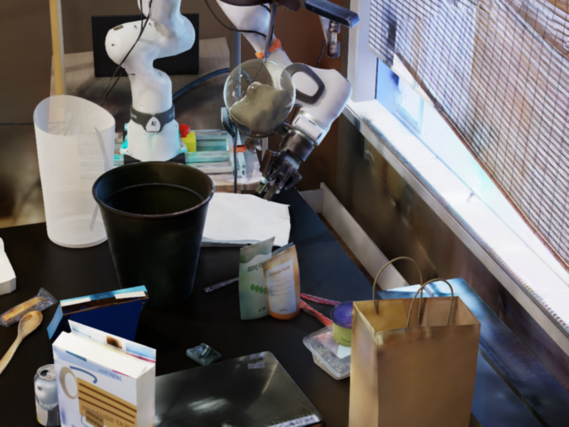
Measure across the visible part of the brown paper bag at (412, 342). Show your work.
Real size ≈ 24.9 cm
Edges: (351, 341), (478, 345)
Apparent size = √((478 − 351)² + (345 − 341)²) = 127 px
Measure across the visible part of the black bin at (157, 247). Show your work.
Real size ≈ 22.9 cm
Edges: (103, 222), (201, 244)
Apparent size = √((201 − 103)² + (244 − 222)²) = 100 px
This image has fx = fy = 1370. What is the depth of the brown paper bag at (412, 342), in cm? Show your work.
Depth = focal length × real size / apparent size = 1370 × 24.9 / 127 = 268.6 cm
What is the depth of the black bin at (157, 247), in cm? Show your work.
Depth = focal length × real size / apparent size = 1370 × 22.9 / 100 = 313.7 cm
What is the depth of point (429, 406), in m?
2.695
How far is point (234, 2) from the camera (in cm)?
228.5
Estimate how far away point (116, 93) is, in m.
4.351
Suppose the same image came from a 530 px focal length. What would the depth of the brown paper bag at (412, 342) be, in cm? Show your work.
Depth = focal length × real size / apparent size = 530 × 24.9 / 127 = 103.9 cm
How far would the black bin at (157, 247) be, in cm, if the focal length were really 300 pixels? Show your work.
Depth = focal length × real size / apparent size = 300 × 22.9 / 100 = 68.7 cm
